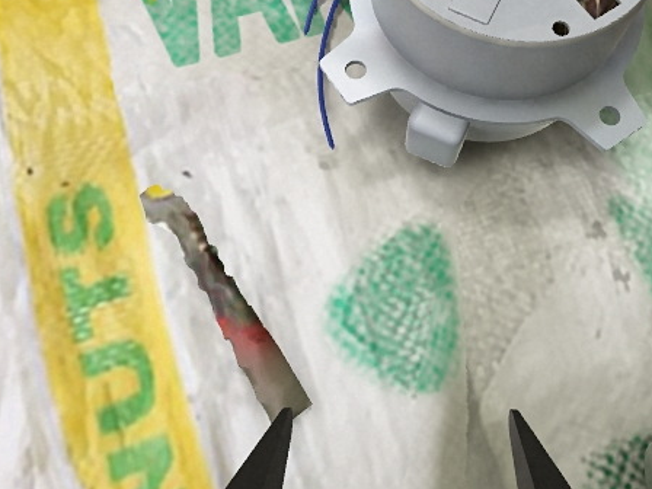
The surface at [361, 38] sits 217 millimeters from the camera.
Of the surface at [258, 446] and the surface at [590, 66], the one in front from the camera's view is the surface at [258, 446].
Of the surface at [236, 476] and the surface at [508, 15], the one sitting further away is the surface at [508, 15].
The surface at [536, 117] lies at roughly 204 millimeters from the camera.
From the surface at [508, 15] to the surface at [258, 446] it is 140 millimeters.
